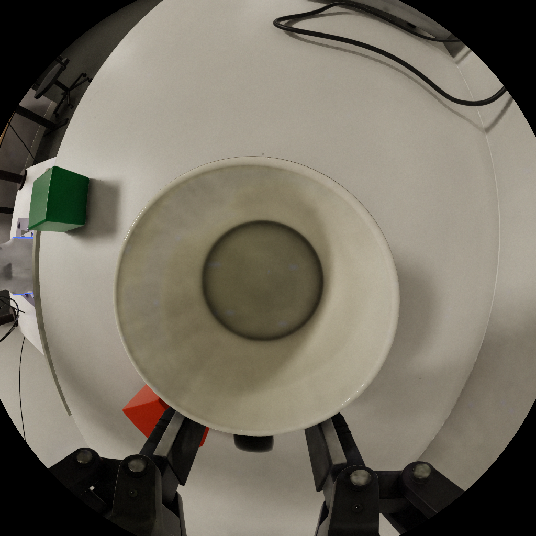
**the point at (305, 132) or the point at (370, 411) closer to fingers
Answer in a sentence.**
The point at (370, 411) is the closer one.

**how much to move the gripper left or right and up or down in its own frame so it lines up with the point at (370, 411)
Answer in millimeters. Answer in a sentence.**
Aligning the claw with the point at (370, 411) in the gripper's frame takes 106 mm to the right and 79 mm down.

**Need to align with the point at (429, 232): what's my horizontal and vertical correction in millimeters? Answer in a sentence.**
The offset is 144 mm to the right and 91 mm up.

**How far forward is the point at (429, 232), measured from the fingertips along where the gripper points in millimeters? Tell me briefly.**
Approx. 65 mm.

